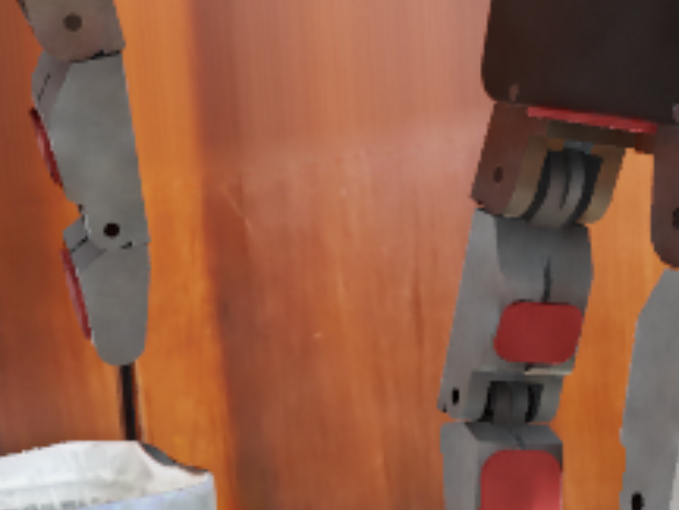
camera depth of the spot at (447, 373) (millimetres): 469
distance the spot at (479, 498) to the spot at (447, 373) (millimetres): 47
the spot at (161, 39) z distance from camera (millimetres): 650
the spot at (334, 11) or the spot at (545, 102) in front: spot at (545, 102)
